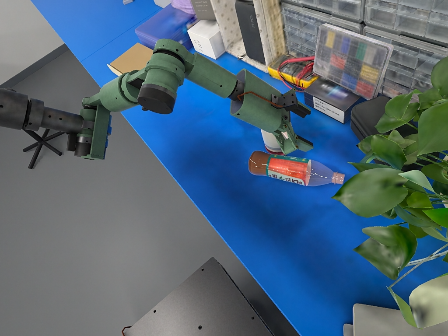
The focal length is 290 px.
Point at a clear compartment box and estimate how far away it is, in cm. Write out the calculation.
Location: (358, 56)
Endpoints: (339, 87), (357, 33)
Size in the image = √((357 - 339)² + (87 - 33)²) = 57 px
Actual size ≈ 13.7 cm
Distance from the camera = focal length × actual size / size in the image = 290 × 13.7 / 57 = 69.7 cm
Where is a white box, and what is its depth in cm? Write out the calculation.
Location: (212, 38)
Endpoints: (200, 20), (213, 59)
Size in the image = √((213 - 200)² + (59 - 20)²) = 41 px
Actual size ≈ 16.5 cm
Distance from the camera = focal length × actual size / size in the image = 290 × 16.5 / 41 = 116.7 cm
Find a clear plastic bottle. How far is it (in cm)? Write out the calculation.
Location: (293, 164)
Endpoints: (248, 160), (343, 179)
Size in the image = √((343 - 248)² + (179 - 160)²) = 97 px
Actual size ≈ 22.7 cm
Distance from the camera = focal length × actual size / size in the image = 290 × 22.7 / 97 = 67.9 cm
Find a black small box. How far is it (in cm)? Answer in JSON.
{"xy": [335, 97], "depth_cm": 78.1}
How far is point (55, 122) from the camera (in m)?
0.613
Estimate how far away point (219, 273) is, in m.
1.087
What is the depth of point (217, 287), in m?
1.061
